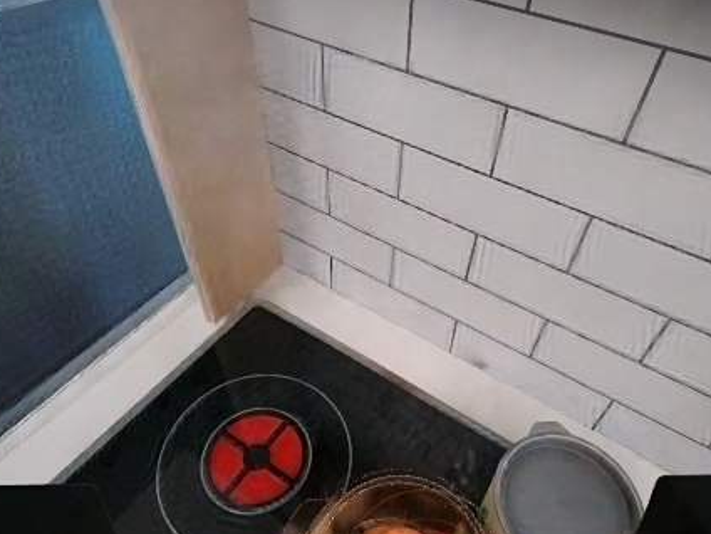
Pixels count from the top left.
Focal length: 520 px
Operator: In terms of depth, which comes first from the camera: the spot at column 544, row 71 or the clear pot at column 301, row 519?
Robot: The spot at column 544, row 71.
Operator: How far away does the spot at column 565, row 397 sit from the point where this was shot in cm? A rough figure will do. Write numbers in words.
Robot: Thirty-one centimetres.
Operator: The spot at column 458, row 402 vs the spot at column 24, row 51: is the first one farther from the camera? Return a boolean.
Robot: False
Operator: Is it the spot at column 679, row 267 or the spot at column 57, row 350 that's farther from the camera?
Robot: The spot at column 57, row 350.
